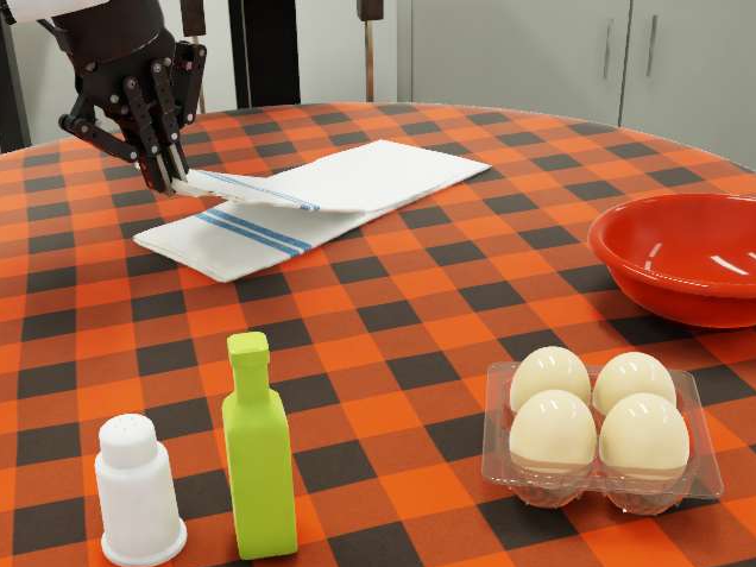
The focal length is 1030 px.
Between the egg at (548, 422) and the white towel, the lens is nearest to the egg.
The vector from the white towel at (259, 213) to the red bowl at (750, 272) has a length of 40.3 centimetres.
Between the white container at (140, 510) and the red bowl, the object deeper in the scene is the red bowl.
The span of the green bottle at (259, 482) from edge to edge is 3.0 centimetres.
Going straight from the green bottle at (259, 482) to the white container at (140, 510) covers 6.2 centimetres.
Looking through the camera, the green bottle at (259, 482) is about 49.3 centimetres away.
